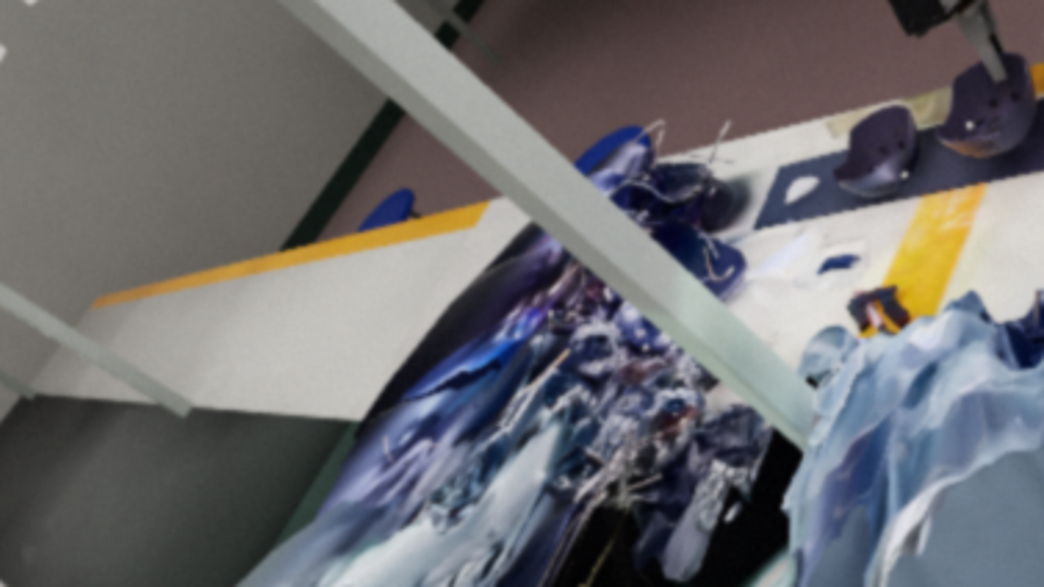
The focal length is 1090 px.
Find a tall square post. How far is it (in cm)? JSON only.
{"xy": [394, 34], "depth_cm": 65.1}
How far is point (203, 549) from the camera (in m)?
1.867
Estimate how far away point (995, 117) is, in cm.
103.0
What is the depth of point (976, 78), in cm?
105.6
